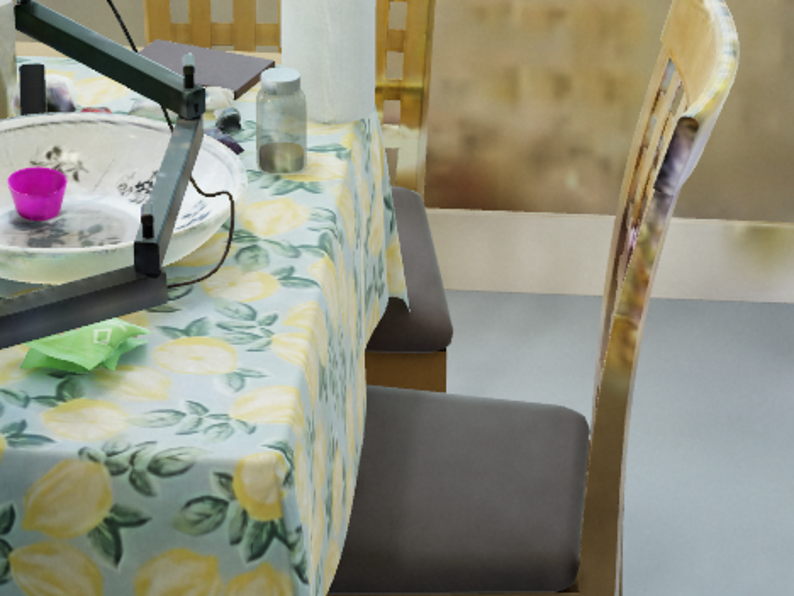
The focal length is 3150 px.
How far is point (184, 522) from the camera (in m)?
2.74
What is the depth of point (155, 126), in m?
3.21
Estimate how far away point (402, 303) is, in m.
3.70
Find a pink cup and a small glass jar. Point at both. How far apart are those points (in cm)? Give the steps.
Pink cup: pixel (39, 204), depth ≈ 310.6 cm
Small glass jar: pixel (279, 131), depth ≈ 324.0 cm
Gap across the image ≈ 23.8 cm
Depth gap = 324.0 - 310.6 = 13.4 cm
Straight-line distance = √(gap across the image² + depth gap²) = √(23.8² + 13.4²) = 27.3 cm
